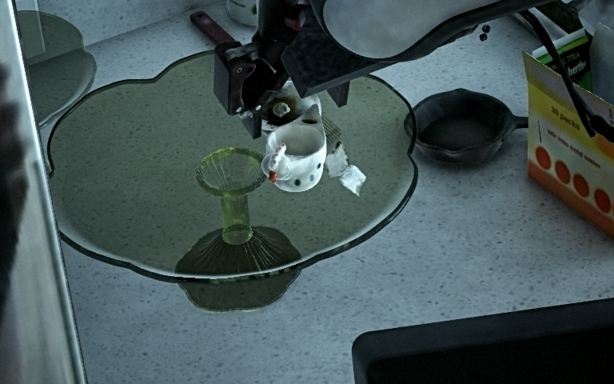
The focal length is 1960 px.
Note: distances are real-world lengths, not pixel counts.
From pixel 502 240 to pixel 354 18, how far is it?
1.419ft

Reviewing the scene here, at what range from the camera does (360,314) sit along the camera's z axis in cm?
160.1

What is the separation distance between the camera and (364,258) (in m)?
1.658

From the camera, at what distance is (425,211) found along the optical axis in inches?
66.99

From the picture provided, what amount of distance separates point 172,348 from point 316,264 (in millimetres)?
151

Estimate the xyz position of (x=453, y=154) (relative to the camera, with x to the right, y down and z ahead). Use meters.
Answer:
(0.129, -0.033, 1.724)

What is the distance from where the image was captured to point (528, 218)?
5.528 feet

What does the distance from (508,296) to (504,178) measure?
0.520ft

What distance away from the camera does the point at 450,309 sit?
1.600 metres

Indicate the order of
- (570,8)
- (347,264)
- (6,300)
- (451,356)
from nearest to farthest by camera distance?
1. (451,356)
2. (6,300)
3. (347,264)
4. (570,8)

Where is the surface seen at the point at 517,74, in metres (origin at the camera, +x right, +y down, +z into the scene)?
(0.199, -0.112, 1.856)

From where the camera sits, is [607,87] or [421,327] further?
[607,87]

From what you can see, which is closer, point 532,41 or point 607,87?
point 607,87

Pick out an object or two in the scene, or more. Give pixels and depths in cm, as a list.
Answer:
- garlic skin [340, 164]: 157.0 cm
- white container [304, 142]: 156.6 cm
- small black skillet [471, 130]: 178.3 cm
- tea package [573, 50]: 167.4 cm

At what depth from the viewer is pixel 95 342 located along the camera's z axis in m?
1.596

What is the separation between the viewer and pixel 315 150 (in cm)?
155.9

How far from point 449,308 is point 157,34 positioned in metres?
0.505

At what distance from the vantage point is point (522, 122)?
175.5 cm
